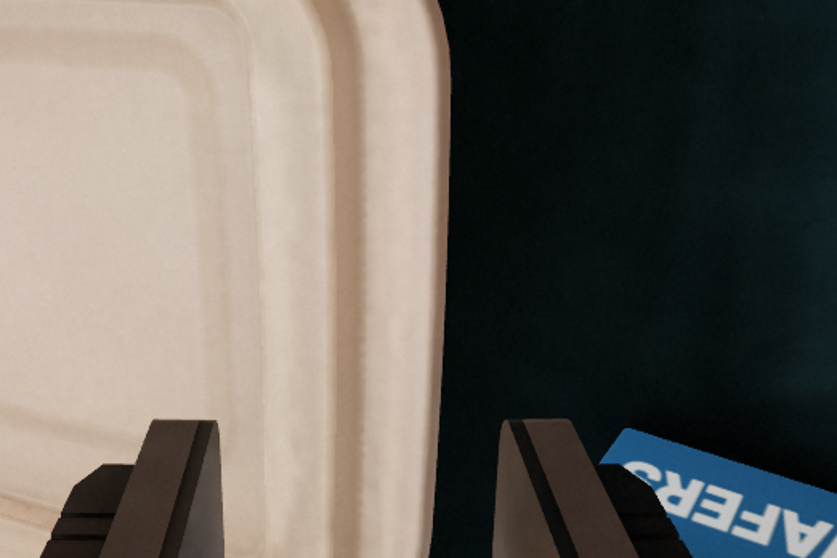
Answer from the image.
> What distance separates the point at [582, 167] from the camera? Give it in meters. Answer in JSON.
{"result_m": 0.197}
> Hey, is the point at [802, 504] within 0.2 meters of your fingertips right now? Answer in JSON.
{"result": true}
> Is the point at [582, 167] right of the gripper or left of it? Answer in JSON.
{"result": "right"}
